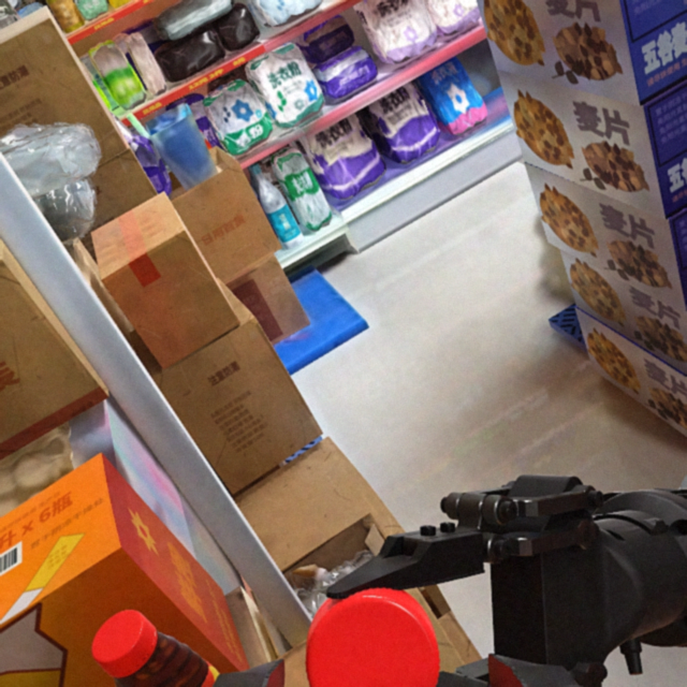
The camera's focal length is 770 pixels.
Query: Needed: the hand-frame displacement taking the fingertips to point (653, 538). Reply in plain English.
Result: 11.6 centimeters right, 2.2 centimeters up and 10.0 centimeters forward, relative to the hand.
Query: Do we move right or left to line up with point (485, 538)? Tell me briefly.
Result: Easy: right.
Query: Along the line the hand is pointing, how far ahead of the fingertips does point (485, 538) lie? Tell me briefly.
Result: 3.6 centimeters.
Query: up or down, end-effector frame, gripper line to point (485, 538), how far
Tell me briefly.
Result: Roughly 3.1 centimeters up.
Query: Sideways and up-down adjustment to point the claw at point (620, 602)? Reply in plain English.
Result: 9.4 centimeters right and 0.1 centimeters up to line up with point (620, 602).
Query: Going 6 centimeters along the direction the fingers point: short of point (620, 602) still? True or false?
Result: True.
